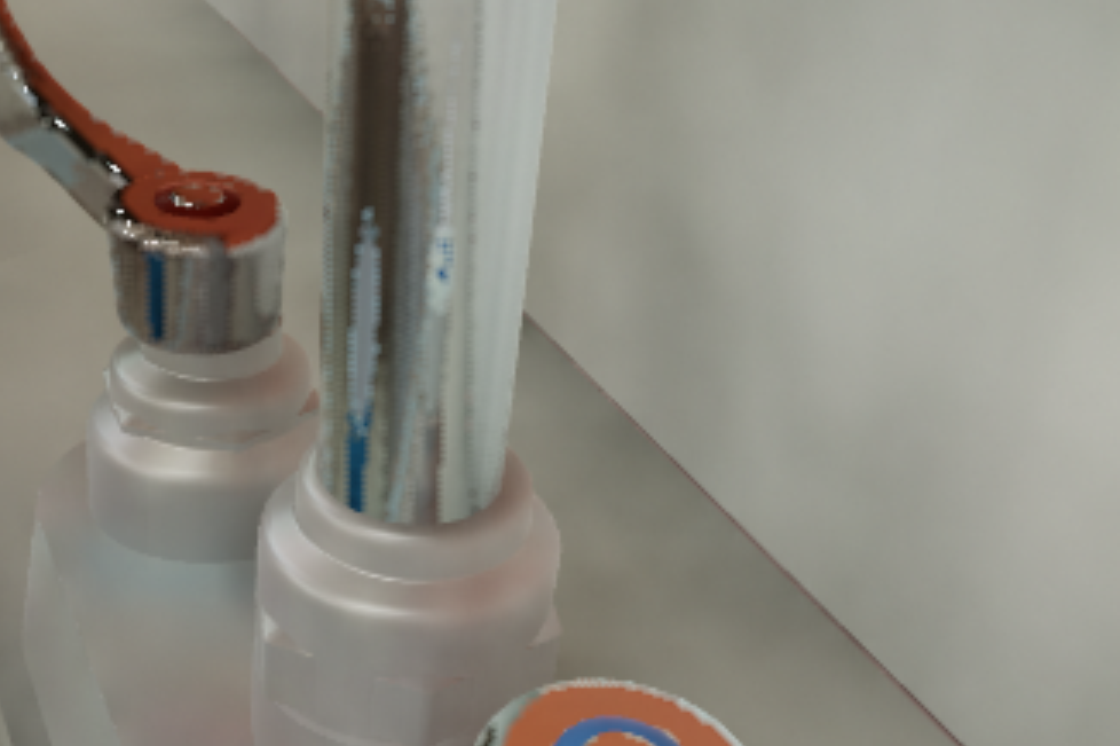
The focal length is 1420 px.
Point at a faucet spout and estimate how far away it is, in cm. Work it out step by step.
Location: (438, 197)
Edge pixels: (326, 49), (552, 54)
Size in the image = √((552 - 326)² + (54 - 49)²) = 226 px
True size ≈ 1.8 cm
Depth = focal length · true size / size in the image = 1420 · 1.8 / 226 = 11.3 cm
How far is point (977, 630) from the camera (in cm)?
19.7
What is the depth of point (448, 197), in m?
0.113
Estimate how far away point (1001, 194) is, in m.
0.178
